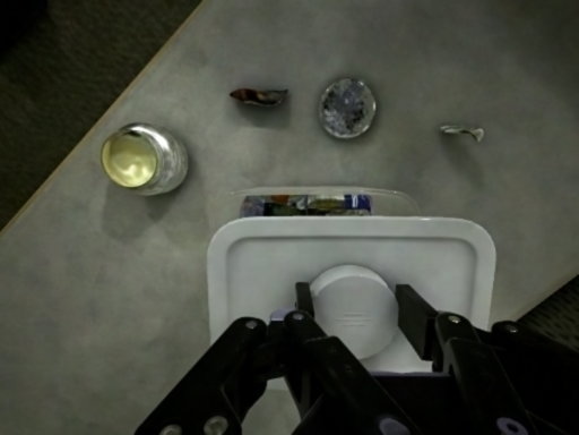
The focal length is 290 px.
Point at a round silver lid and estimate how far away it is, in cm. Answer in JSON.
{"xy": [353, 99], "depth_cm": 32.5}
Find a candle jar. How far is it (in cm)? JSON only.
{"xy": [143, 146], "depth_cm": 30.6}
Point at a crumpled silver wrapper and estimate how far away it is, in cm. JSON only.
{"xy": [473, 130], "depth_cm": 30.4}
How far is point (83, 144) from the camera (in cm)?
35.4
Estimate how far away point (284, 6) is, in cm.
32.1
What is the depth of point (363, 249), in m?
0.161
